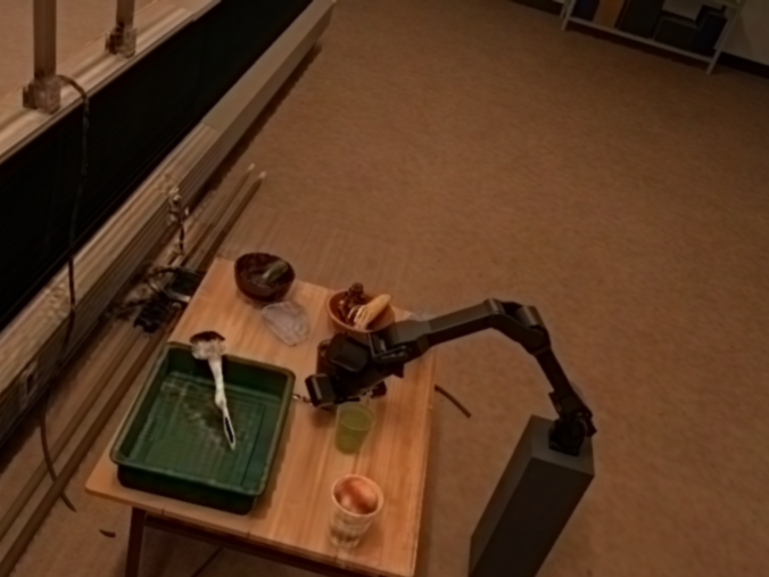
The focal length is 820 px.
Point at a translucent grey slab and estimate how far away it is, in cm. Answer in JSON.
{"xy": [283, 327], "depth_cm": 188.0}
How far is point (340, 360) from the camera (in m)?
1.52
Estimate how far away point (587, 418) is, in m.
1.70
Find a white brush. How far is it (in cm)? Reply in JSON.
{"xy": [206, 346], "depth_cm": 161.2}
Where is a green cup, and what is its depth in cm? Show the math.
Pixel: (354, 418)
Edge pixels: (339, 451), (362, 404)
Span in the image = sqrt((362 - 339)**2 + (451 - 404)**2) = 52 px
Physical span ~ 10.2 cm
Depth = focal length * physical span / span in the image = 820 * 10.2 / 52 = 160.8 cm
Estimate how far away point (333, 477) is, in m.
1.56
